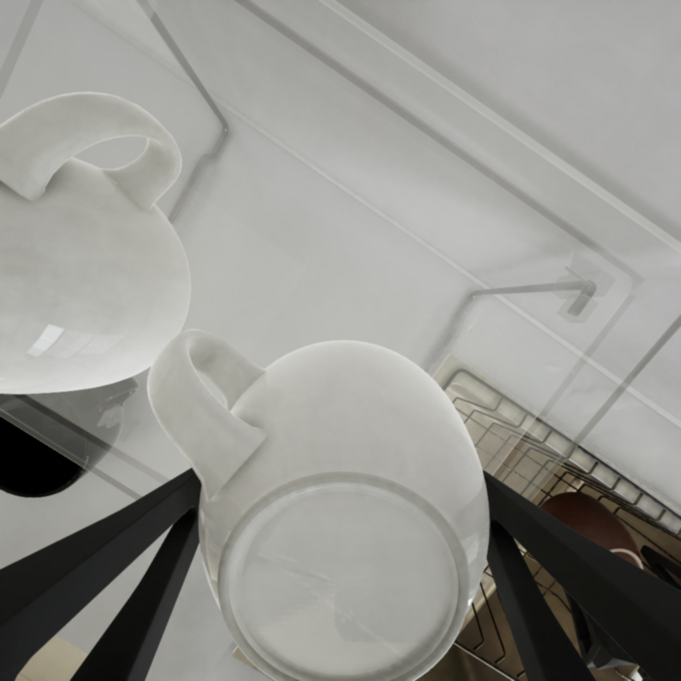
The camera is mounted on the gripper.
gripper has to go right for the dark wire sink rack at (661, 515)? yes
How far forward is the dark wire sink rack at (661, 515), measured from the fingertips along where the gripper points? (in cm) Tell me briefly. 13.8 centimetres in the pointing direction.
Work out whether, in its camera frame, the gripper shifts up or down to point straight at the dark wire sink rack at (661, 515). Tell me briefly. Down.
